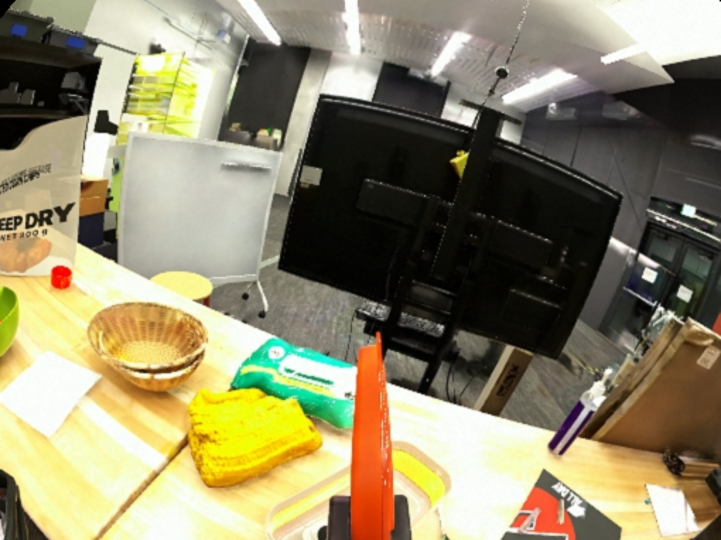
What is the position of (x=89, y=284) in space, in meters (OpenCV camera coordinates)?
(-0.699, 0.023, 0.604)

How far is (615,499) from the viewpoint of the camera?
0.355 meters

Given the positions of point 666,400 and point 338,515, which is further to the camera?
point 666,400

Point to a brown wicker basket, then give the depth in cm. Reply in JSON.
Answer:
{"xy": [153, 351], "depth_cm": 46.0}

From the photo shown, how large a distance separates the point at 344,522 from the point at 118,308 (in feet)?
1.846

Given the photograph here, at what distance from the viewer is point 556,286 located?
4.087 ft

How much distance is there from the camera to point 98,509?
19.5cm

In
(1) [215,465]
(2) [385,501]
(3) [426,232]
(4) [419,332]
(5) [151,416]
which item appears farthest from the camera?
(4) [419,332]

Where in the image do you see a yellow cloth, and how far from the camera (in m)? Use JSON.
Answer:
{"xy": [252, 434], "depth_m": 0.355}

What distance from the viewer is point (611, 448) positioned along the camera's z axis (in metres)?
0.510

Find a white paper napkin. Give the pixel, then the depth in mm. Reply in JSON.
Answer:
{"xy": [40, 397], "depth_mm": 276}

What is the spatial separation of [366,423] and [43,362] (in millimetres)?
621

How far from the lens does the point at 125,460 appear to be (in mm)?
277

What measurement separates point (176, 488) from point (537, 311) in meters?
1.461

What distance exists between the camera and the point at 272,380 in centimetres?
46.8

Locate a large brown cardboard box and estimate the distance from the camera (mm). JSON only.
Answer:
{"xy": [684, 416], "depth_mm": 432}

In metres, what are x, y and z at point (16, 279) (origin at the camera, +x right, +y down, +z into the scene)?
(-0.917, -0.002, 0.478)

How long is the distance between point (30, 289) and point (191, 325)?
0.528 m

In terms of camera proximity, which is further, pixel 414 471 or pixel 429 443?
pixel 429 443

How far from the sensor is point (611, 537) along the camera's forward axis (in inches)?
10.43

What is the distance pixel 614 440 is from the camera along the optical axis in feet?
1.724
